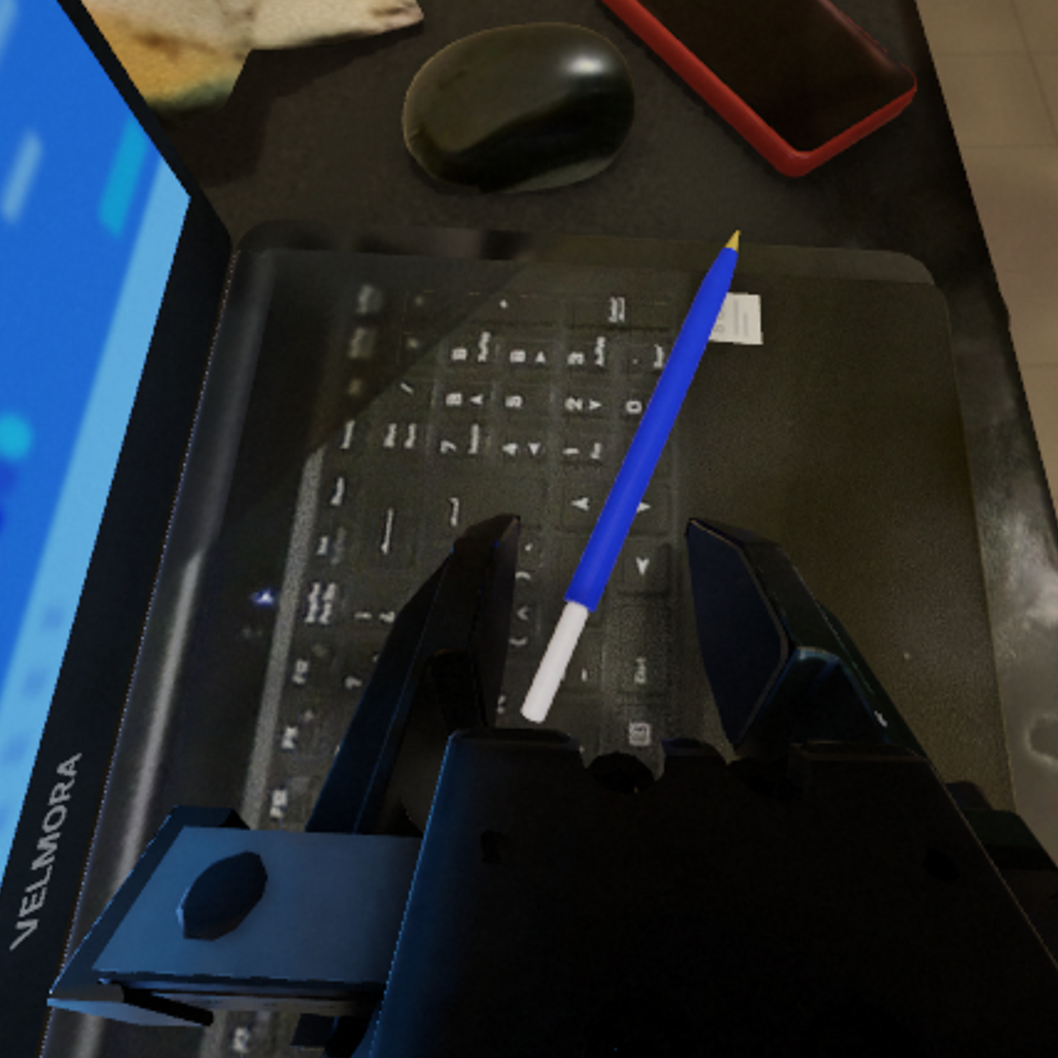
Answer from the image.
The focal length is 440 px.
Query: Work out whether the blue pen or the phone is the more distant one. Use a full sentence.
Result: Comparing how far the blue pen and the phone are from the camera, the farther is the phone.
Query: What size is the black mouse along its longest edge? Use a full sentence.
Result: Lengthwise, the black mouse comes in at around 95 millimeters.
